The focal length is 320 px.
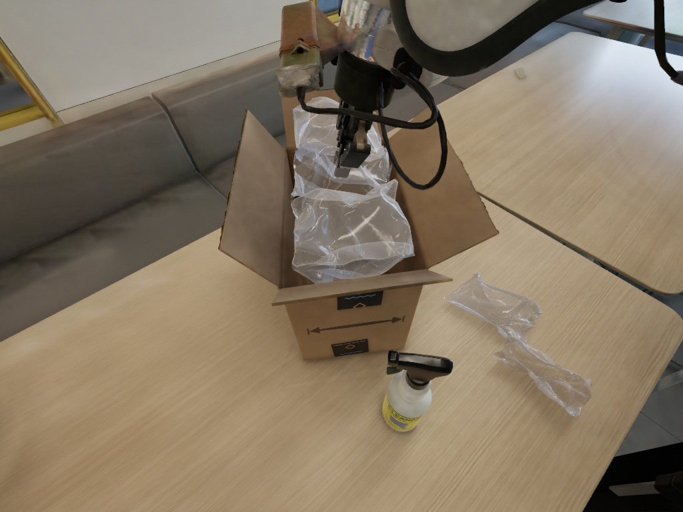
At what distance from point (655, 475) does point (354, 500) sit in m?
0.57

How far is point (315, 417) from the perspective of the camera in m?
0.57

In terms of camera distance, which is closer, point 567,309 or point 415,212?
point 415,212

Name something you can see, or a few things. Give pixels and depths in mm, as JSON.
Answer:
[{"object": "clear plastic bag", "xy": [515, 313], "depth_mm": 631}, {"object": "clear air pillow", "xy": [561, 389], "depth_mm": 525}, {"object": "spray bottle", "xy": [401, 407], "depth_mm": 465}]

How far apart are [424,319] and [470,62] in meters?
0.56

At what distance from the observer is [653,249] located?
31.45 inches

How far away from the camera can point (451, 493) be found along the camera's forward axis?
1.647 ft

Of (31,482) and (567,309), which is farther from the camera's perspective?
(567,309)

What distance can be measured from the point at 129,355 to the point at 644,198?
1.37 metres

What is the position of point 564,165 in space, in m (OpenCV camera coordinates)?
(0.706, -0.288, 1.015)

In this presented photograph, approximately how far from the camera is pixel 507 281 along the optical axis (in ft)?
2.45

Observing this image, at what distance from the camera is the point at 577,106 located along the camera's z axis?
4.068ft

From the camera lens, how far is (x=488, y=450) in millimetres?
537

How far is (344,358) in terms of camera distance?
0.64 m

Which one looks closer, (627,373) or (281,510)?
(281,510)

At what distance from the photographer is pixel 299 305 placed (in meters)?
0.47

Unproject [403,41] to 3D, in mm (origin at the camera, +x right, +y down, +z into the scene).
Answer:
(44, -154, 230)

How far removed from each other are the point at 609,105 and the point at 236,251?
1.55 m
